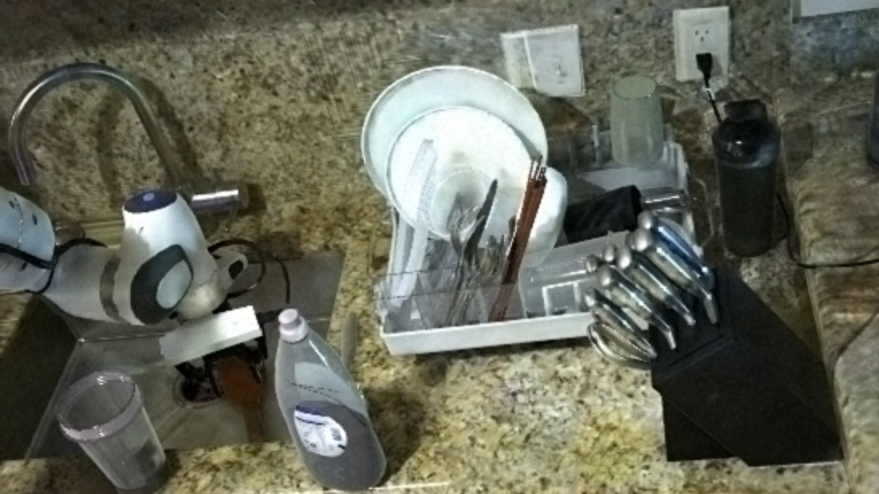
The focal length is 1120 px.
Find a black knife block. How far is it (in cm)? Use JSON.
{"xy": [741, 366], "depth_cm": 119.8}
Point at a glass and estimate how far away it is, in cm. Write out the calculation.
Pixel: (628, 102)
Endpoints: (636, 76), (636, 166)
Apparent size = 166 - 76 = 90 px
True size ≈ 13.0 cm
Depth = focal length × true size / apparent size = 1120 × 13.0 / 90 = 161.8 cm
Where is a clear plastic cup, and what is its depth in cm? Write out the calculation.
Pixel: (92, 412)
Endpoints: (75, 382), (167, 479)
Apparent size = √((167 - 75)² + (479 - 382)²) = 134 px
True size ≈ 17.0 cm
Depth = focal length × true size / apparent size = 1120 × 17.0 / 134 = 142.1 cm
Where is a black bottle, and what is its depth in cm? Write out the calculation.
Pixel: (736, 198)
Endpoints: (719, 209), (775, 206)
Apparent size = √((775 - 719)² + (209 - 206)²) = 56 px
True size ≈ 7.5 cm
Depth = focal length × true size / apparent size = 1120 × 7.5 / 56 = 150.0 cm
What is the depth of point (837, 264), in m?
1.372
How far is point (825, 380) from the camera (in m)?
1.335
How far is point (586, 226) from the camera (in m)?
1.519
